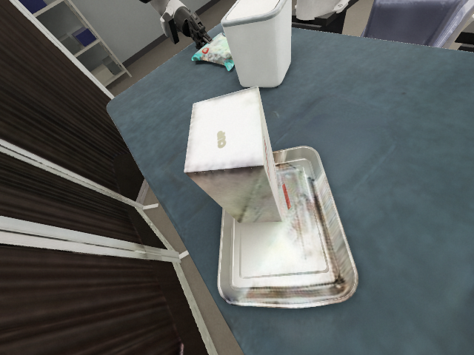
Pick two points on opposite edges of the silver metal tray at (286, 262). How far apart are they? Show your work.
Actual size ≈ 19.4 cm
Opposite edges: (219, 243), (340, 220)
Size in pixels = √((340 − 219)² + (243 − 220)²) = 123 px
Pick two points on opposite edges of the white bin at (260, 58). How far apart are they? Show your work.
Actual size ≈ 17.0 cm
Opposite edges: (227, 43), (291, 43)
Size in pixels = 291 − 227 = 64 px
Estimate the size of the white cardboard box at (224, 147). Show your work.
Actual size ≈ 19.7 cm
Opposite edges: (214, 97), (241, 222)
Size in pixels = √((241 − 214)² + (222 − 97)²) = 128 px
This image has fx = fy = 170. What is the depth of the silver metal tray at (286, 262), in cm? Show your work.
Distance = focal length × actual size / size in pixels = 170 × 19.4 / 123 = 26.8 cm
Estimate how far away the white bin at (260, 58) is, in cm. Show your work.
Distance = focal length × actual size / size in pixels = 170 × 17.0 / 64 = 45.2 cm
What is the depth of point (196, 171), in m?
0.163
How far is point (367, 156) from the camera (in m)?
0.315
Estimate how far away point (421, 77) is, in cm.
36.7
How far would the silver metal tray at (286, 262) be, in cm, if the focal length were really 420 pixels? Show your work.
Distance = focal length × actual size / size in pixels = 420 × 19.4 / 123 = 66.2 cm
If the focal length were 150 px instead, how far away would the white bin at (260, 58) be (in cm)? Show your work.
Distance = focal length × actual size / size in pixels = 150 × 17.0 / 64 = 39.8 cm
